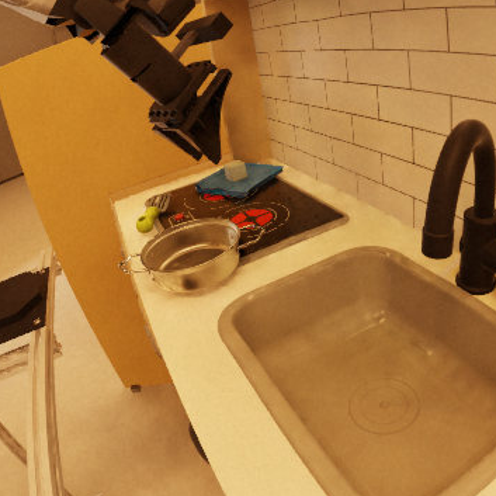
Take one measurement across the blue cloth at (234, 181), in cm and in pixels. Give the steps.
Physical span: about 12.5 cm
Opposite edges: (196, 189), (279, 173)
Apparent span = sqrt((279 - 196)^2 + (189 - 173)^2) = 85 px
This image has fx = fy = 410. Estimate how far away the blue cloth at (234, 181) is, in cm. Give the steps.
Distance = focal length * physical span / apparent span = 410 * 12.5 / 85 = 60.3 cm
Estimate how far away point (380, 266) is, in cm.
38.4
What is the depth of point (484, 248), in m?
0.29
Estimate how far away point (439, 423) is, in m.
0.28
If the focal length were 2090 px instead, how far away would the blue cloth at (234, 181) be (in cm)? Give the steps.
Distance = focal length * physical span / apparent span = 2090 * 12.5 / 85 = 307.4 cm
